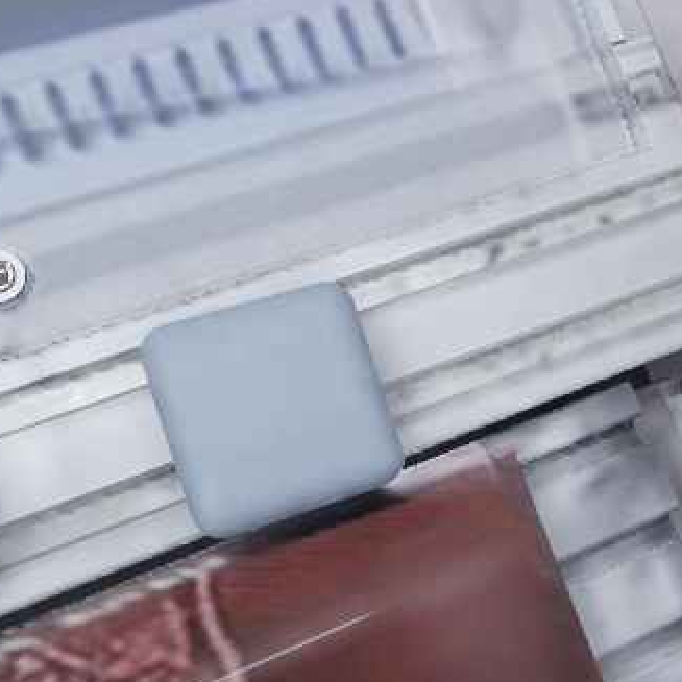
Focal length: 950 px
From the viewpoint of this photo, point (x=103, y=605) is 23.7 centimeters away.
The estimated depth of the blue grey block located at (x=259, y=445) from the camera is 22.1 centimeters.
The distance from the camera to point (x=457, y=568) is 24.7 centimeters.
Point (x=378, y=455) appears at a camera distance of 22.4 centimeters.
